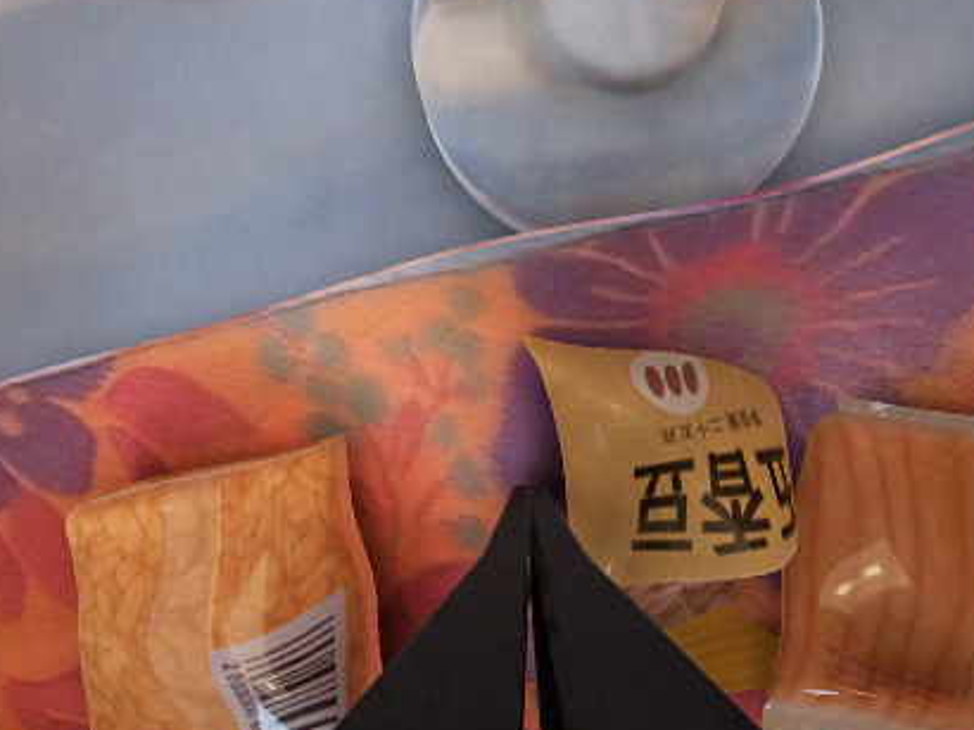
**does the gripper need to shift right to line up with pixel (485, 486)
Reply YES or NO.**
NO

**How far in front of the tool tip does pixel (485, 372) sit along the gripper's axis, ignoring sideways offset? [cm]**
1.4 centimetres

**Determine the left-right offset of pixel (485, 372) from the fingertips. [cm]**
1.0 centimetres to the left

**What distance along the pointing axis separates the jaws from pixel (485, 486)? [cm]**
0.6 centimetres

